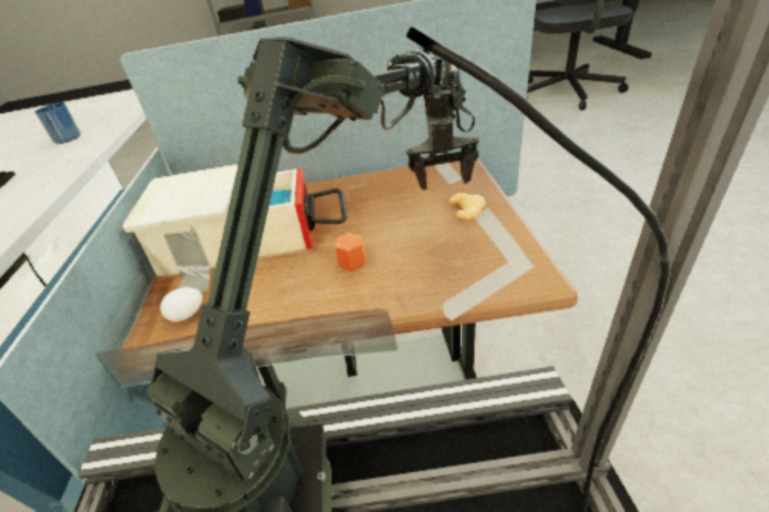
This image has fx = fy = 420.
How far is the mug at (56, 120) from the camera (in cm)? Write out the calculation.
Actual span ~ 12.4 cm
Edge pixels: (48, 106), (69, 142)
Apparent span = sqrt((69 - 48)**2 + (142 - 106)**2) = 42 px
Distance from the camera = focal length * actual span / apparent span = 420 * 12.4 / 42 = 124.0 cm
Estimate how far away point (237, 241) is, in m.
0.286
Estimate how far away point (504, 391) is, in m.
0.425
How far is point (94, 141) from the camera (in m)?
1.166
